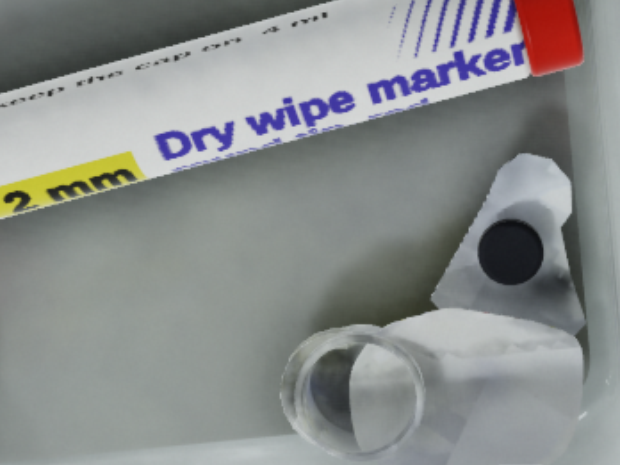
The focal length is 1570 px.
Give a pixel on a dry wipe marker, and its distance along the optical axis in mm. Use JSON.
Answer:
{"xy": [211, 106], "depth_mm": 231}

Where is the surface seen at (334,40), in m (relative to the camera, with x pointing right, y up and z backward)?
(0.003, 0.028, -0.228)

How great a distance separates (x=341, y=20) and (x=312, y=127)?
1.6cm

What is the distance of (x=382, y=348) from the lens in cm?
24.5

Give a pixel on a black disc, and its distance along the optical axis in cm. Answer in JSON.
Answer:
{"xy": [513, 248], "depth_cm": 24.0}

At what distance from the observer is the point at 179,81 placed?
23.1 centimetres

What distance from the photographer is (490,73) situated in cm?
22.9

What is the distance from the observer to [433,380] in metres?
0.249

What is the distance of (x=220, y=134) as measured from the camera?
0.233 metres

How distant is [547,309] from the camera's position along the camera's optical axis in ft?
0.806

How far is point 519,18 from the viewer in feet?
0.738

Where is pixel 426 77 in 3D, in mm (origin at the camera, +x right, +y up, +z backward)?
(17, 22, -228)

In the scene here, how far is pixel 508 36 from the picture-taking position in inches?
8.87
